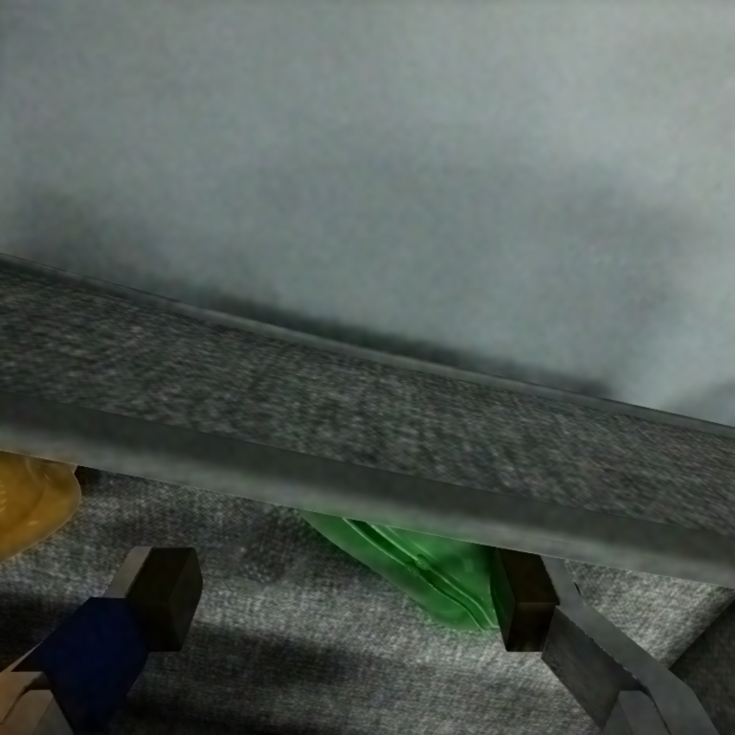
Could you tell me how far to the left or right point (174, 99) is from the fingers? Answer: Left by 0.067 m.
How far must you still advance to be level with point (174, 99)? Answer: 0.115 m.
What's the planar correction from the current tool axis to point (336, 625)? Answer: Left by 0.005 m, down by 0.051 m.
What lateral correction lines the TCP up with point (264, 522)? Answer: Left by 0.025 m.
Looking at the wrist camera feed, what's the up/down separation between point (174, 99) and the gripper's pointing line? Answer: Up by 0.112 m.
Robot self-check: advance 0.007 m in gripper direction; still short of point (336, 625)? (Y/N) Answer: Y.
What's the approach distance from the fingertips to point (264, 522)? Answer: 0.019 m.
